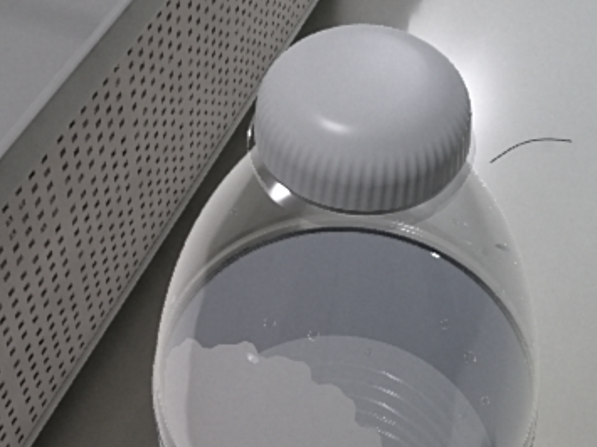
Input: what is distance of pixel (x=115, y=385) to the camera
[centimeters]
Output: about 31.9 cm
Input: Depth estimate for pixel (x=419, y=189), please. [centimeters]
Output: about 11.0 cm
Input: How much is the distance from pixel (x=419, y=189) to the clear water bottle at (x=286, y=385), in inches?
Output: about 1.3 in
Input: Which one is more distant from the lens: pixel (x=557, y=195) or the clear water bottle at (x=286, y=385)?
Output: pixel (x=557, y=195)
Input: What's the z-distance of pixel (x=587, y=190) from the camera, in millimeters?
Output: about 372 mm
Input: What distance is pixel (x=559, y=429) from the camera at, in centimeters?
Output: about 30.9 cm
